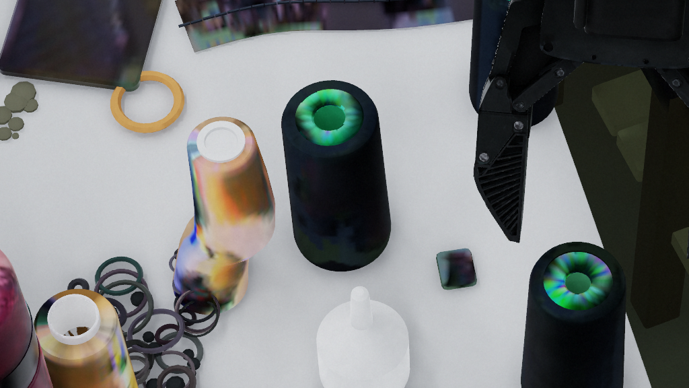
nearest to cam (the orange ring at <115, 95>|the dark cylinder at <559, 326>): the dark cylinder
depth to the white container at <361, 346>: 1.41 m
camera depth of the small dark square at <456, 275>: 1.48 m
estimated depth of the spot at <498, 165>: 1.29 m
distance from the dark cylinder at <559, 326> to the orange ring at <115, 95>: 0.35 m
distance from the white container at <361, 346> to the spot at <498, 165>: 0.17 m
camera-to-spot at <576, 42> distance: 1.24 m
